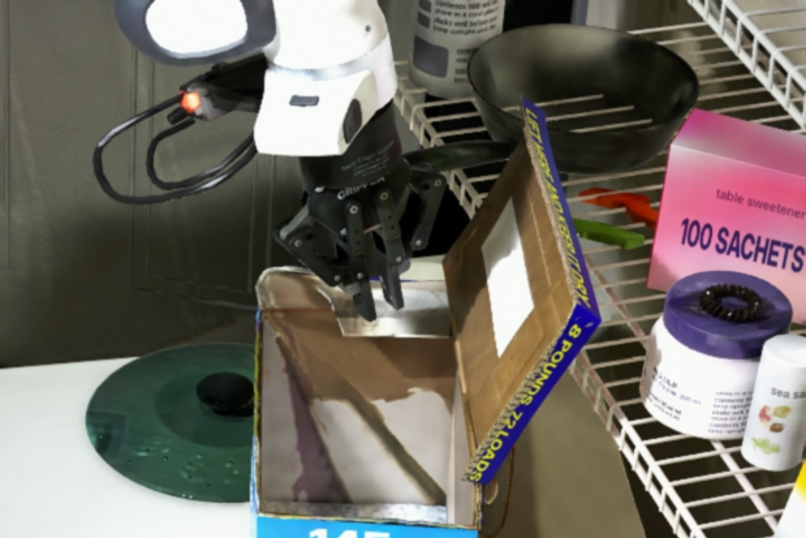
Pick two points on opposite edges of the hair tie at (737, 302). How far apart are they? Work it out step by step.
True size ≈ 4.4 cm
Edges: (699, 302), (763, 302)
Size in pixels = 763 − 699 = 64 px
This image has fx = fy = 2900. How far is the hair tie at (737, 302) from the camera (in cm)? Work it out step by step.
Distance from the camera = focal length × true size ÷ size in pixels = 2900 × 4.4 ÷ 64 = 199.4 cm
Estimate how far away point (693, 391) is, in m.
2.04
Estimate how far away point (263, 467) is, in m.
2.39
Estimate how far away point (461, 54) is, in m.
2.46
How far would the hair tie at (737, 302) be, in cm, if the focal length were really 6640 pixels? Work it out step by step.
Distance from the camera = focal length × true size ÷ size in pixels = 6640 × 4.4 ÷ 64 = 456.5 cm
